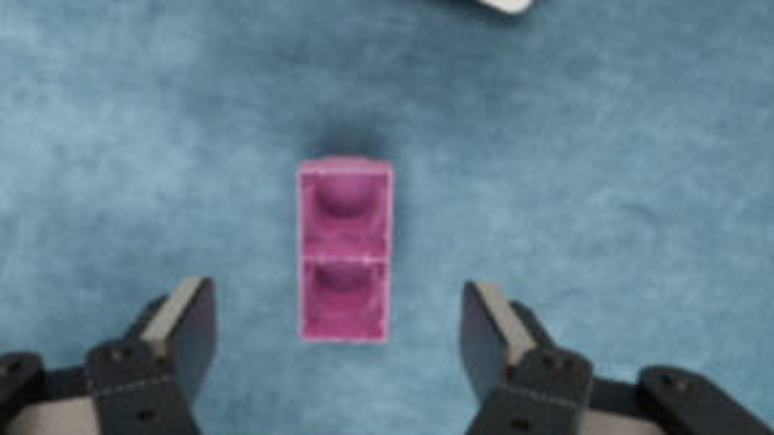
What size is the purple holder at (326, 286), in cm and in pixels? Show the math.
Actual size ≈ 6.5 cm
Edges: (344, 158), (344, 340)
Size in the image = 340 - 158 = 182 px
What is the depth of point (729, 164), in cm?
22.6
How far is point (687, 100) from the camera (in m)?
0.220
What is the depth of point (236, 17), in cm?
21.9
